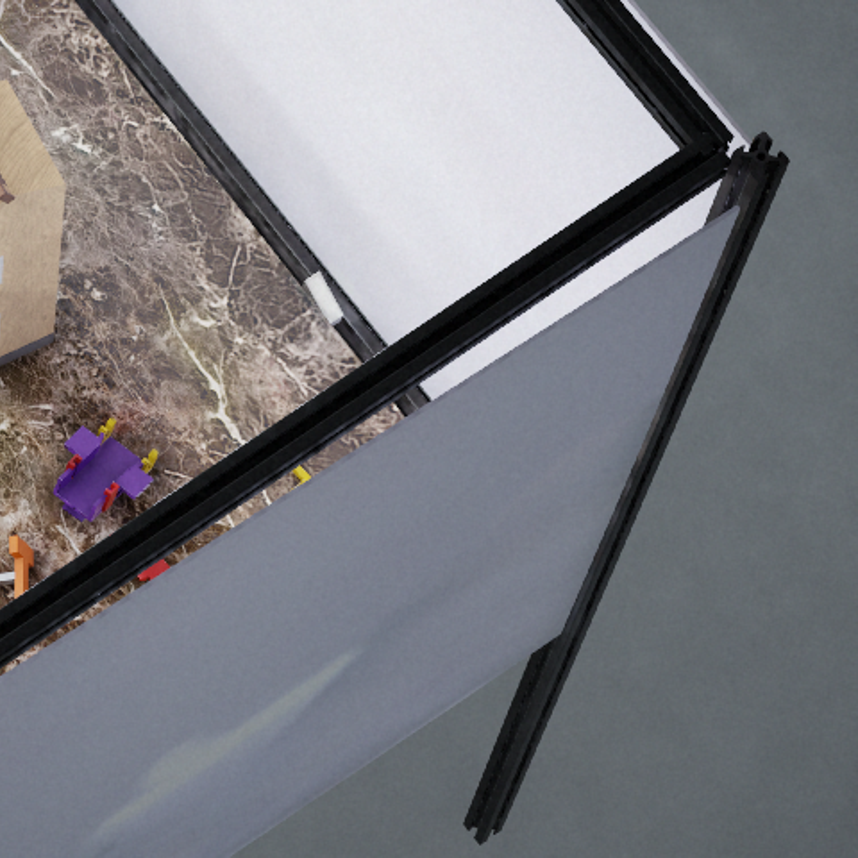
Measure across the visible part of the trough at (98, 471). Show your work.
True span ≈ 8.6 cm
Edges: (62, 508), (123, 447)
Span in the image = sqrt((123 - 62)^2 + (508 - 447)^2) = 86 px
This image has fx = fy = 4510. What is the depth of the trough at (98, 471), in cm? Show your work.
Depth = focal length * true span / span in the image = 4510 * 8.6 / 86 = 451.0 cm
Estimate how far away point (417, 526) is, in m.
3.617
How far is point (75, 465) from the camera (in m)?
4.259
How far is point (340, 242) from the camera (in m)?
4.355
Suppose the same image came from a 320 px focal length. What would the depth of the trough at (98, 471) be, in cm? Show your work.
Depth = focal length * true span / span in the image = 320 * 8.6 / 86 = 32.0 cm
